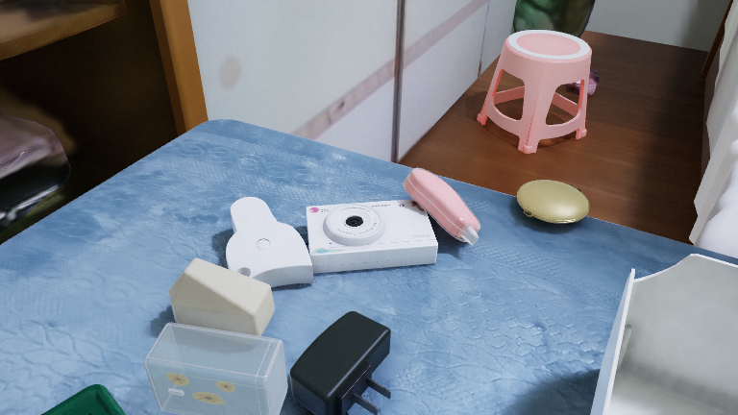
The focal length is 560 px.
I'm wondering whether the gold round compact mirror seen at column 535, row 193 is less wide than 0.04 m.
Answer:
no
